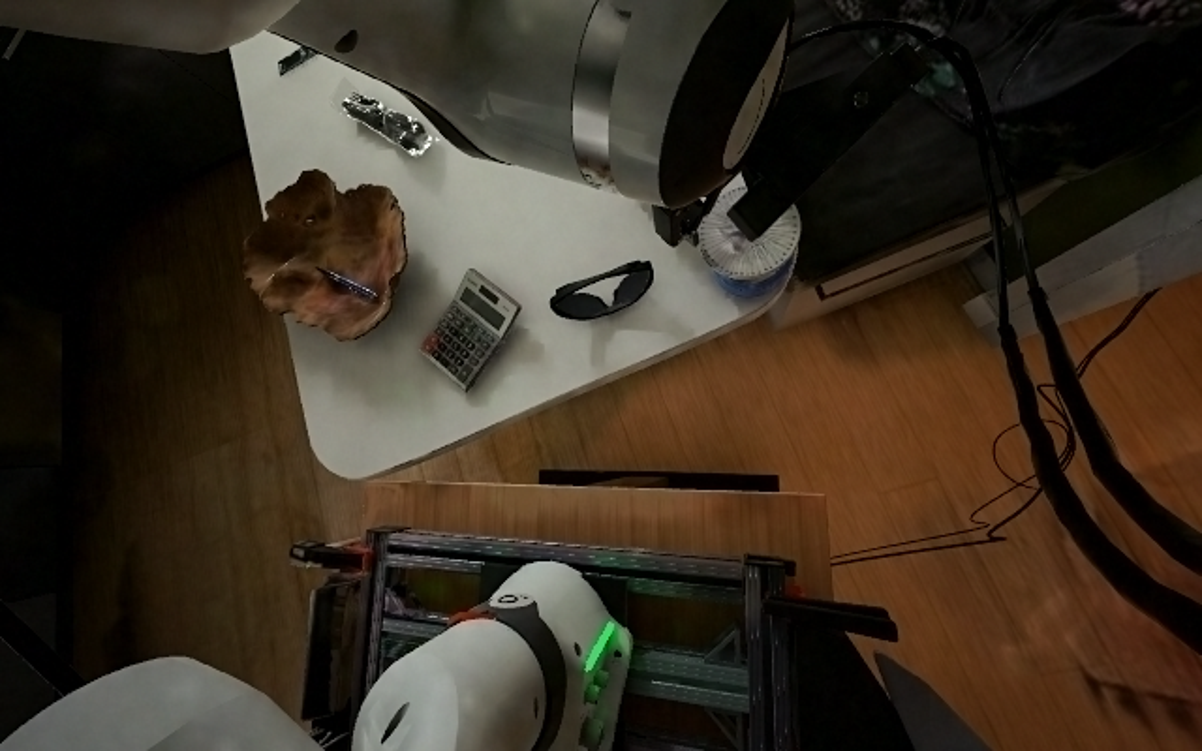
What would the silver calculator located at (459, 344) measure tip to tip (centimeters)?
14 centimetres.

